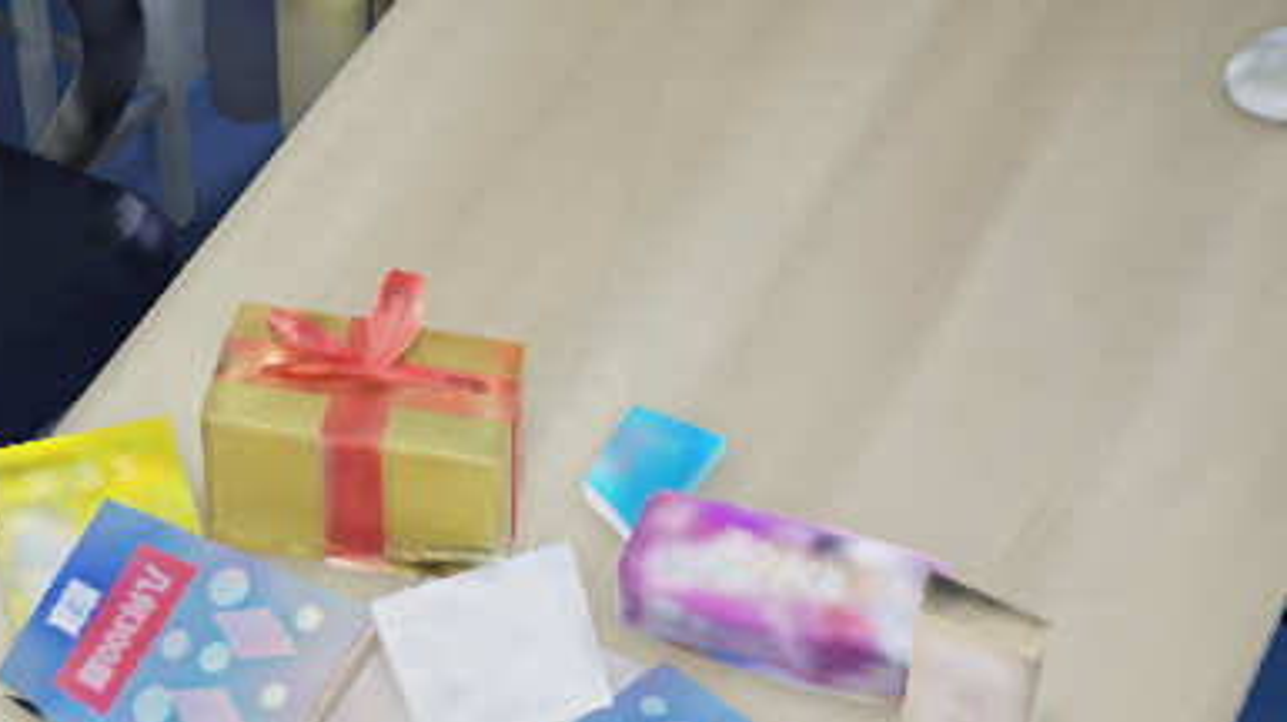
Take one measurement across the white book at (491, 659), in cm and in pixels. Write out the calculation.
Physical size: about 13.3 cm
Edges: (401, 690), (591, 626)
Apparent size = sqrt((591 - 401)^2 + (690 - 626)^2) = 200 px
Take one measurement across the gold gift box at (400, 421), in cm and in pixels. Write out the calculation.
Physical size: about 21.0 cm
Edges: (207, 396), (524, 438)
Apparent size = sqrt((524 - 207)^2 + (438 - 396)^2) = 320 px
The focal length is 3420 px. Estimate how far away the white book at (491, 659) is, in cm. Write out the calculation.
Depth = focal length * physical size / apparent size = 3420 * 13.3 / 200 = 227.4 cm
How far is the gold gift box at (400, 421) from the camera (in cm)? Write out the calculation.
Depth = focal length * physical size / apparent size = 3420 * 21.0 / 320 = 224.4 cm
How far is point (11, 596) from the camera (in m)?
2.286
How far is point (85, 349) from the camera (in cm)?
287.3
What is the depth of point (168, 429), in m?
2.389
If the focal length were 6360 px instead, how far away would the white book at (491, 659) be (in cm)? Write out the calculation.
Depth = focal length * physical size / apparent size = 6360 * 13.3 / 200 = 422.9 cm
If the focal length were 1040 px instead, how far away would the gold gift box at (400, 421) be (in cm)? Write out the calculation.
Depth = focal length * physical size / apparent size = 1040 * 21.0 / 320 = 68.2 cm
